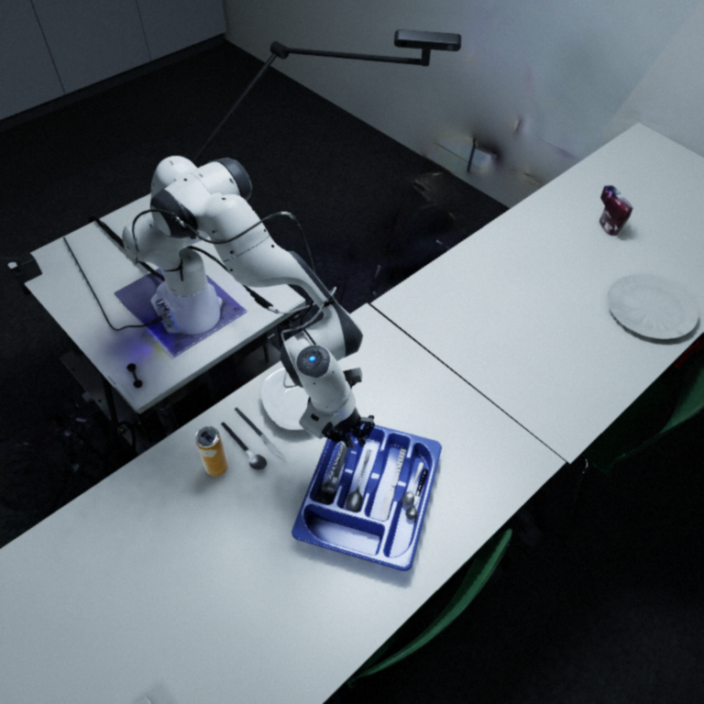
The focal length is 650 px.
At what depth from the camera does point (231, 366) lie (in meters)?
2.016

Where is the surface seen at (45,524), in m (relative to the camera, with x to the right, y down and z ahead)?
(-0.726, 0.409, 1.534)

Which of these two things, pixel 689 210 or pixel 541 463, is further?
pixel 689 210

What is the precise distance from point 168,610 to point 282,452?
1.486 ft

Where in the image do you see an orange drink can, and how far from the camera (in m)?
(209, 436), 1.518 m

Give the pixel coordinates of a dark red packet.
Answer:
(621, 205)

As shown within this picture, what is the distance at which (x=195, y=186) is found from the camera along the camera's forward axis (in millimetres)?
1297

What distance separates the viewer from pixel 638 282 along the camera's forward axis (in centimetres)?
201.9

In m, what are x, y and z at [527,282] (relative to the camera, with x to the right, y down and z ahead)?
(0.553, -0.218, 2.041)

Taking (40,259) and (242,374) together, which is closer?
(40,259)

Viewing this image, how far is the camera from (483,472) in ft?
5.326

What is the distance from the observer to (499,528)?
1531 millimetres

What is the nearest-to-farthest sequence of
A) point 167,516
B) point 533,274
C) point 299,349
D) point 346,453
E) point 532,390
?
point 299,349, point 167,516, point 346,453, point 532,390, point 533,274

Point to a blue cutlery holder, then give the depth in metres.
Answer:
(352, 528), 1.529 metres

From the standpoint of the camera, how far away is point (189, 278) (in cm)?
171.7

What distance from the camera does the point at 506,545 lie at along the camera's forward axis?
4.824ft

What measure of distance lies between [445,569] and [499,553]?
12.8 cm

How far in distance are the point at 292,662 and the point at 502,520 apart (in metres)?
0.575

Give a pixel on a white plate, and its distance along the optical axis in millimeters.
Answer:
(638, 294), 2000 millimeters

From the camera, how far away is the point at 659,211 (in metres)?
2.262

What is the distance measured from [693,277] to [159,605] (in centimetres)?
181.9
